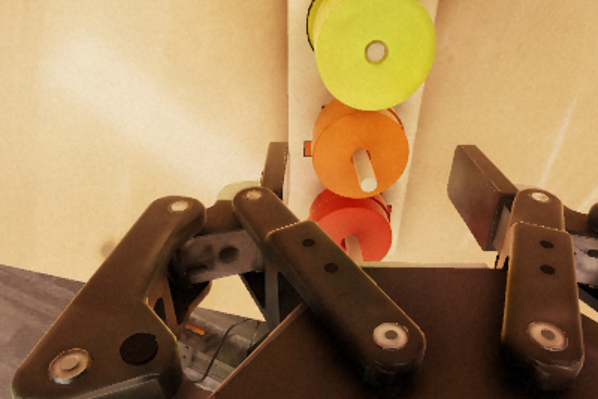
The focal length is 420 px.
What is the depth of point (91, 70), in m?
0.17
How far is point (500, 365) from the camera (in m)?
0.07
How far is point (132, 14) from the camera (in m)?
0.16
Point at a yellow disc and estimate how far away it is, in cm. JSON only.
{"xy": [353, 27], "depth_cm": 12.3}
